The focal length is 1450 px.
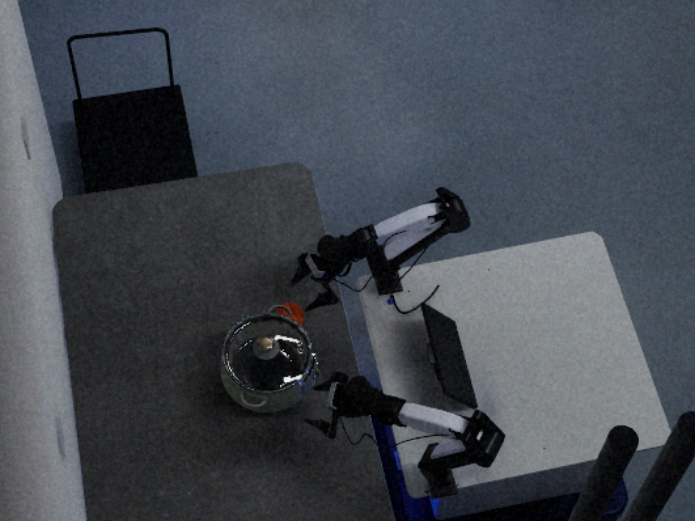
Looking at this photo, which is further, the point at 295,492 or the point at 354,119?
the point at 354,119

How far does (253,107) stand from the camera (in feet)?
17.37

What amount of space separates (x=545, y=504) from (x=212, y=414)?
3.744 ft

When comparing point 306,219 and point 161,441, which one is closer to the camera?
point 161,441

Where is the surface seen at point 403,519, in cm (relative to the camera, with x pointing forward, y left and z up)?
(439.4, -17.1, -78.5)

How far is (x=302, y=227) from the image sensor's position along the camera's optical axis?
4151 mm

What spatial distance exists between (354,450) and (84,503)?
27.98 inches

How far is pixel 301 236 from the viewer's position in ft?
13.57

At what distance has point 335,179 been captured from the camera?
5.14 meters

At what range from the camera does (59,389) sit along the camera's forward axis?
11.472ft

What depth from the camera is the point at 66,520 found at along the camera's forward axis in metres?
3.09

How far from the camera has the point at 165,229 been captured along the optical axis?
413.0cm

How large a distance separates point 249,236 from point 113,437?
714mm

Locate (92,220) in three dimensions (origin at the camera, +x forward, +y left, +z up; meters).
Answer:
(4.138, 0.732, 0.114)

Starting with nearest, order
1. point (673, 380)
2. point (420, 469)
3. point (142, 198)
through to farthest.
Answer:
1. point (420, 469)
2. point (142, 198)
3. point (673, 380)

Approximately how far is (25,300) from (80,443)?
908 mm

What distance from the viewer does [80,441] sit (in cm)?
378.8

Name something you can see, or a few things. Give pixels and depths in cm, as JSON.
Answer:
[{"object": "clear lid", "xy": [254, 352], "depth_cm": 375.5}, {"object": "green pot", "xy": [289, 393], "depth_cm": 376.5}]
